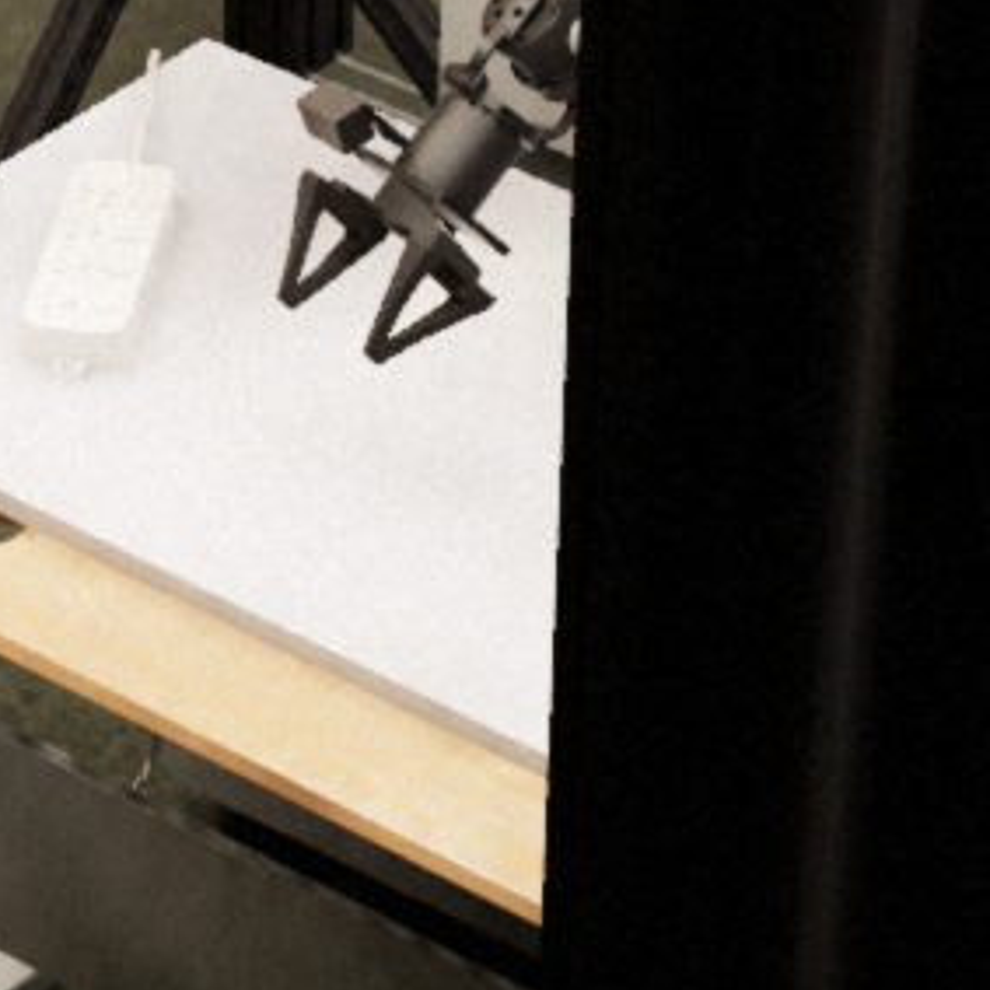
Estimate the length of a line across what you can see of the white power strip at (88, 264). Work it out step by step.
True span ≈ 7.2 cm
Edges: (46, 250), (153, 286)
Apparent span = √((153 − 46)² + (286 − 250)²) = 113 px
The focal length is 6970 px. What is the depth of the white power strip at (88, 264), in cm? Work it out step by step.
Depth = focal length × true span ÷ apparent span = 6970 × 7.2 ÷ 113 = 444.1 cm
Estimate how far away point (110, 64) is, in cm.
595.3
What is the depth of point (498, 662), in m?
4.114
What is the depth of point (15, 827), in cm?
452.8
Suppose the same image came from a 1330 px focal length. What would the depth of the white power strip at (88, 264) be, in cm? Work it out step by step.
Depth = focal length × true span ÷ apparent span = 1330 × 7.2 ÷ 113 = 84.7 cm
